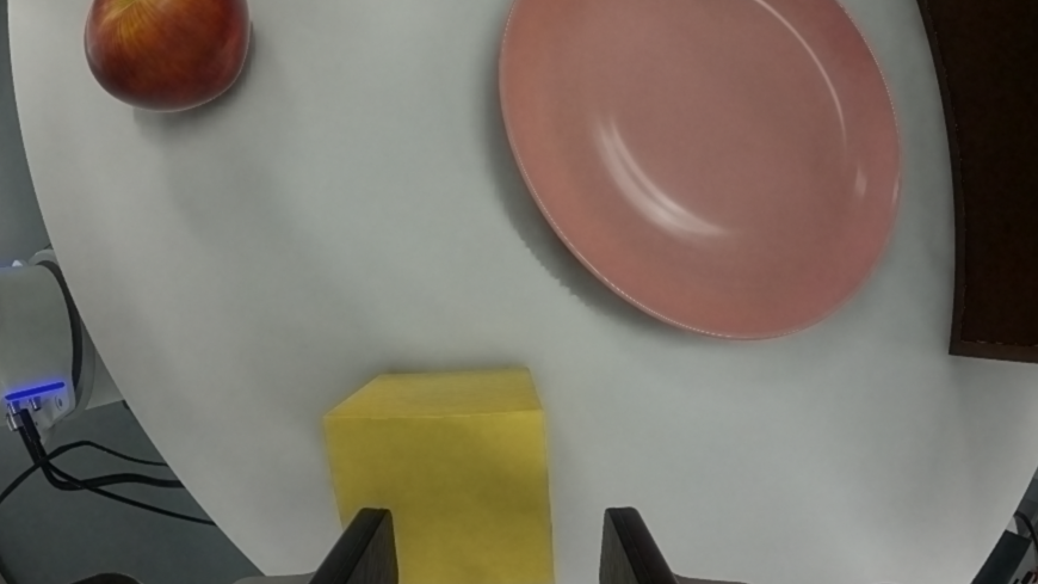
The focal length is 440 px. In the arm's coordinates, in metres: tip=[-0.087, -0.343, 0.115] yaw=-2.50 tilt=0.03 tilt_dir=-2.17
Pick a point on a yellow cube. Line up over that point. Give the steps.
Yellow cube: at (462, 529)
Going straight down, the gripper lands at: (498, 492)
Offset right in the picture ≈ -0.010 m
Offset up in the picture ≈ -0.012 m
Picture right, in the arm's axes = (cos(yaw), sin(yaw)) = (cos(-2.50), sin(-2.50)) = (-0.801, -0.598)
Picture up, in the arm's axes = (-sin(yaw), cos(yaw)) = (0.598, -0.801)
Move = offset right · picture right + offset up · picture up = -0.010 · (-0.801, -0.598) + (-0.012) · (0.598, -0.801) = (0.001, 0.016) m
New position = tip + move = (-0.087, -0.343) + (0.001, 0.016) = (-0.086, -0.327) m
Length of the move = √(0.001² + 0.016²) = 0.016 m
Already lined up (within 0.02 m)? 0.016 < 0.02, so yes
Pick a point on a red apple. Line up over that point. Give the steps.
Red apple: at (174, 23)
Going straight down, the gripper lands at: (498, 492)
Offset right in the picture ≈ -0.123 m
Offset up in the picture ≈ 0.147 m
Picture right, in the arm's axes = (cos(yaw), sin(yaw)) = (cos(-2.50), sin(-2.50)) = (-0.801, -0.598)
Picture up, in the arm's axes = (-sin(yaw), cos(yaw)) = (0.598, -0.801)
Move = offset right · picture right + offset up · picture up = -0.123 · (-0.801, -0.598) + 0.147 · (0.598, -0.801) = (0.186, -0.044) m
New position = tip + move = (-0.087, -0.343) + (0.186, -0.044) = (0.099, -0.387) m
Length of the move = √(0.186² + (-0.044)²) = 0.191 m
Already lined up (within 0.02 m)? 0.191 ≥ 0.02, so no
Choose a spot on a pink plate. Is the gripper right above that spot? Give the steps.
Pink plate: at (749, 185)
Going straight down, the gripper lands at: (498, 492)
Offset right in the picture ≈ 0.107 m
Offset up in the picture ≈ 0.097 m
Picture right, in the arm's axes = (cos(yaw), sin(yaw)) = (cos(-2.50), sin(-2.50)) = (-0.801, -0.598)
Picture up, in the arm's axes = (-sin(yaw), cos(yaw)) = (0.598, -0.801)
Move = offset right · picture right + offset up · picture up = 0.107 · (-0.801, -0.598) + 0.097 · (0.598, -0.801) = (-0.028, -0.142) m
New position = tip + move = (-0.087, -0.343) + (-0.028, -0.142) = (-0.115, -0.485) m
Length of the move = √((-0.028)² + (-0.142)²) = 0.145 m
Lined up (within 0.02 m)? 0.145 ≥ 0.02, so no
